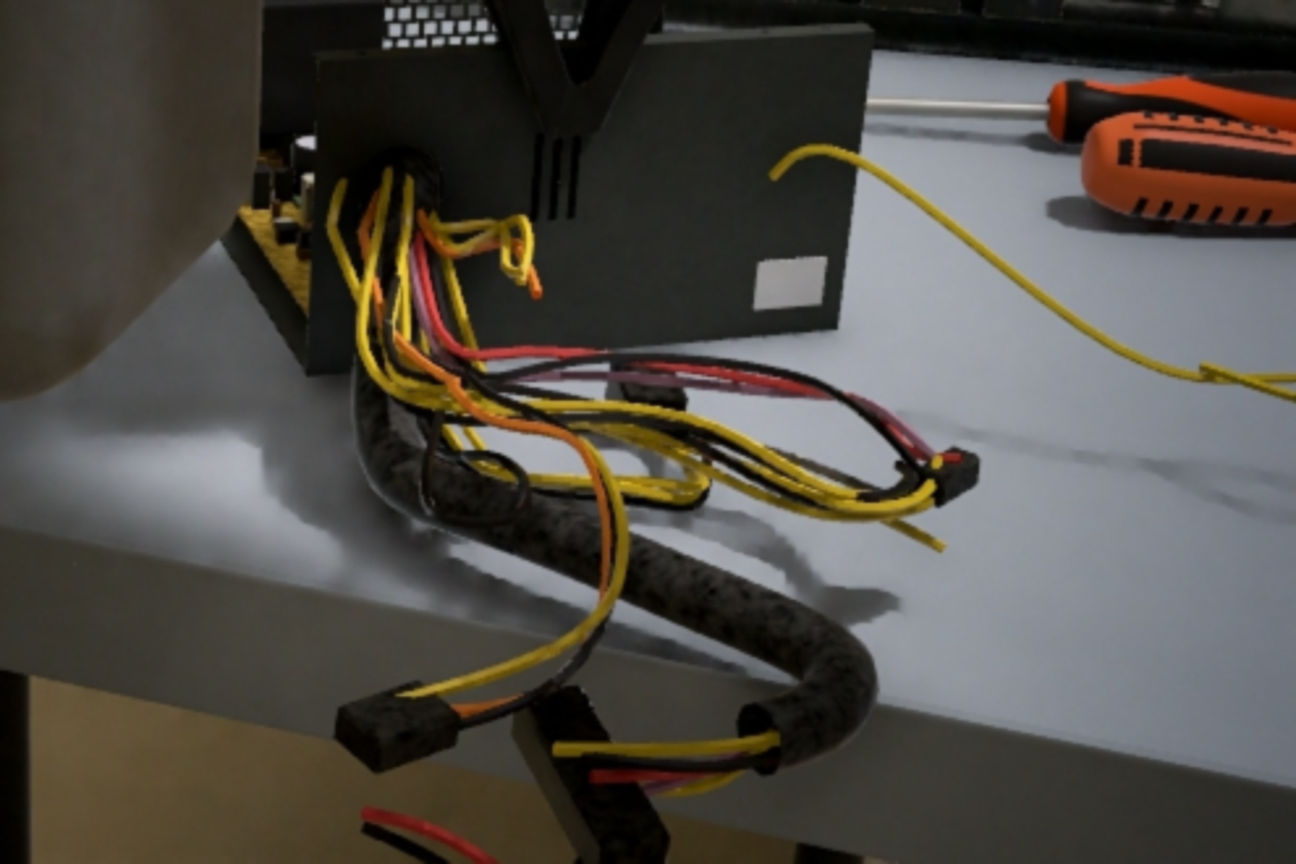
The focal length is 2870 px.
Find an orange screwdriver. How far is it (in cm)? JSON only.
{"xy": [1192, 189], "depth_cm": 84.0}
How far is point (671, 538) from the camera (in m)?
0.66
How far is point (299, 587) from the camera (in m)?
0.63
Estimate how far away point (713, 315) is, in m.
0.75
